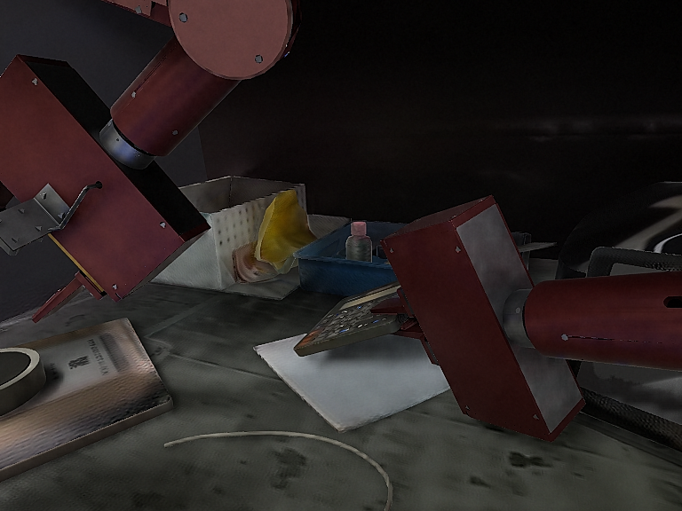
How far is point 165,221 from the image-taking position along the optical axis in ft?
0.97

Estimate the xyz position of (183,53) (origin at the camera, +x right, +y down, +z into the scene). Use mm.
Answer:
(-96, -123, 258)

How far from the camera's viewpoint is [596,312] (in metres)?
0.21

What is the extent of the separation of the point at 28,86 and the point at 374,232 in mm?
614

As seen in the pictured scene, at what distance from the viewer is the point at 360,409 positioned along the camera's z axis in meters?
0.39

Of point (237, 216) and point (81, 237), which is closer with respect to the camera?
point (81, 237)

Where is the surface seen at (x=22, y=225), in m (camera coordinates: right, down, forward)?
(-0.222, -0.021, 0.294)

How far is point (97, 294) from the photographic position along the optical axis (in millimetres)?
330

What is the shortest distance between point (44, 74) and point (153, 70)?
8.4cm

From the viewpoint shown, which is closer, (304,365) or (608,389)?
(608,389)

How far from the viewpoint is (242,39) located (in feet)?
0.63

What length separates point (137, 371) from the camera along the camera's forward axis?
1.480 ft

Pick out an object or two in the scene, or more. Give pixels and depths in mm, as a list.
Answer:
- cable [377, 467]: 326 mm
- calculator [346, 329]: 415 mm
- brown cardboard box [88, 392]: 418 mm

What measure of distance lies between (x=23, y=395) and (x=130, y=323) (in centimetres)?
16.6

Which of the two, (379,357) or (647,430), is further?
(379,357)

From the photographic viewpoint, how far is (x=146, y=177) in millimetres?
308

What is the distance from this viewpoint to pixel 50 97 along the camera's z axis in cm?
28.2

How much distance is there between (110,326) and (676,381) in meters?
0.61
